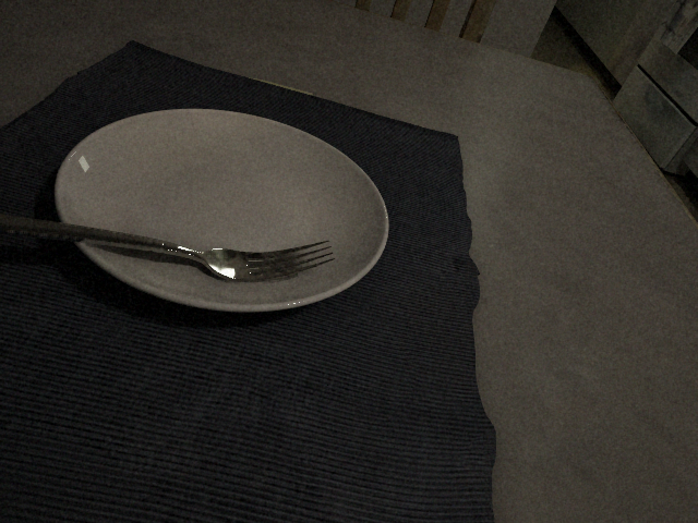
In the comparison between point (286,457) and the fork located at (230,269), the closer to the camera is point (286,457).
By my estimate, point (614,186) is 52 centimetres from the camera.
The fork located at (230,269) lies at a distance from point (352,332) of about 8 centimetres.
From the viewpoint of this photo, point (686,314) is 39 centimetres away.
